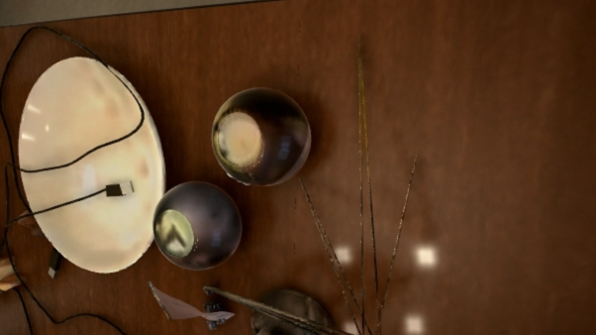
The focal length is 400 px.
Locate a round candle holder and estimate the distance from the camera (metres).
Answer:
(250,124), 0.281 metres

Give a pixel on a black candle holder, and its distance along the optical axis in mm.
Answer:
[205, 232], 318 mm

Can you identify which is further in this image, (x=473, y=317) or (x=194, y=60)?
(x=194, y=60)

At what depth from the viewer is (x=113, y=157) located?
42.1 cm

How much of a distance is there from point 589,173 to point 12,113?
60.4 centimetres

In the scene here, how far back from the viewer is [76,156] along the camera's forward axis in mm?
447

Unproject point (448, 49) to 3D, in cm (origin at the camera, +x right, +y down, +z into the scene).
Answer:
(10.3, -8.1, 27.1)

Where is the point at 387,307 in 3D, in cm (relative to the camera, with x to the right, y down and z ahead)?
(7.1, 11.2, 31.6)

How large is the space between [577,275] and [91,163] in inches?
17.81

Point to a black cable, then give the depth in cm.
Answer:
(124, 189), 41.3 cm

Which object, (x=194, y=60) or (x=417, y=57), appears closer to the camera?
(x=417, y=57)

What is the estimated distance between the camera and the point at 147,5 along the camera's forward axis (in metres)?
1.378

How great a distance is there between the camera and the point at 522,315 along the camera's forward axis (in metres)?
0.273

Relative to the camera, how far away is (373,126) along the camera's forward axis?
0.301 m

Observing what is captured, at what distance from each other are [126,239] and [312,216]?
0.214m

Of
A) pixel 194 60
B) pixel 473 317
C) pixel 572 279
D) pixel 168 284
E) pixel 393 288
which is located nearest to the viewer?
pixel 572 279

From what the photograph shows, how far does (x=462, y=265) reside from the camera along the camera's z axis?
0.286 meters

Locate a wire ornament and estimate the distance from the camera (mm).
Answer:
[268, 311], 198 mm

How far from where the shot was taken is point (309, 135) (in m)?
0.302

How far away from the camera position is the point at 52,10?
1.594m

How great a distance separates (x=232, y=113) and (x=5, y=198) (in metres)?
0.436
